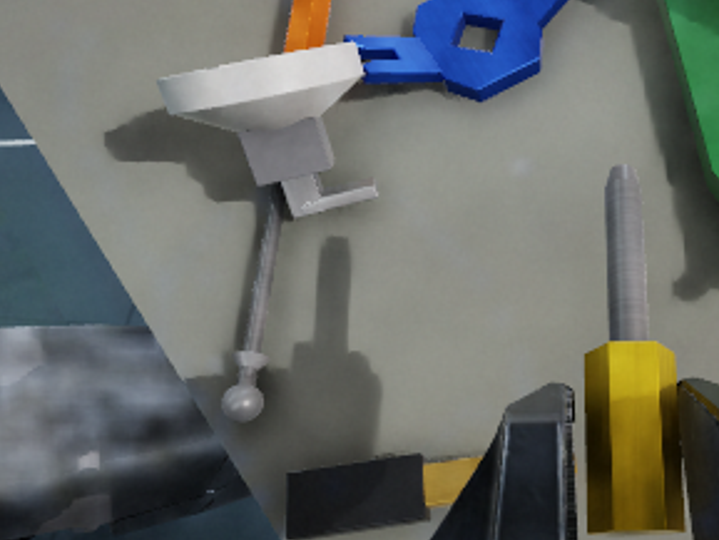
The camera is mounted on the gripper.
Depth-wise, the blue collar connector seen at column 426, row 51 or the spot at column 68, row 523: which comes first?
blue collar connector seen at column 426, row 51
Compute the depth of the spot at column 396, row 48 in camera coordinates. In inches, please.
8.4
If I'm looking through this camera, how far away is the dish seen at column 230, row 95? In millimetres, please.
176
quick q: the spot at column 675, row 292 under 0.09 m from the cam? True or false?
False
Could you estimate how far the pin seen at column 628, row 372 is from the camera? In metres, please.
0.093
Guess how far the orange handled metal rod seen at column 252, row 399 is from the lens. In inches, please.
7.2
